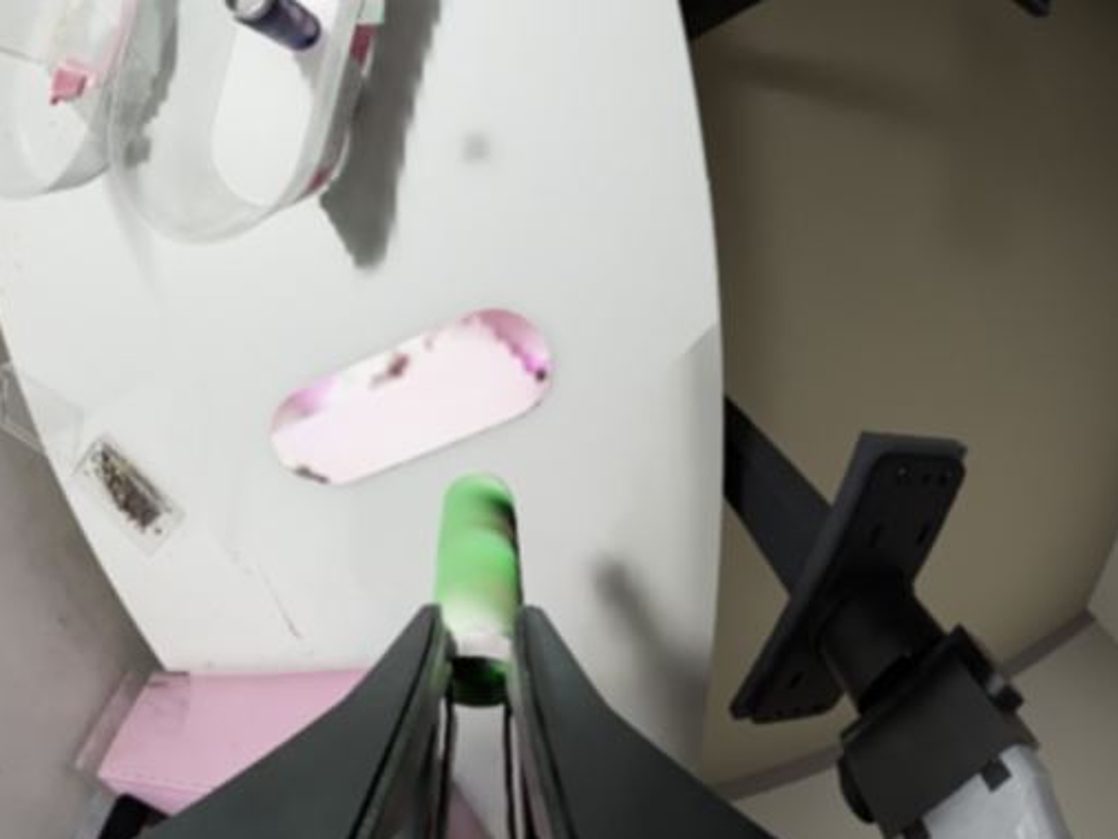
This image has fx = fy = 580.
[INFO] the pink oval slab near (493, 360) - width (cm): 4.8
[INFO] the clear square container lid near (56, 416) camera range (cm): 24.3
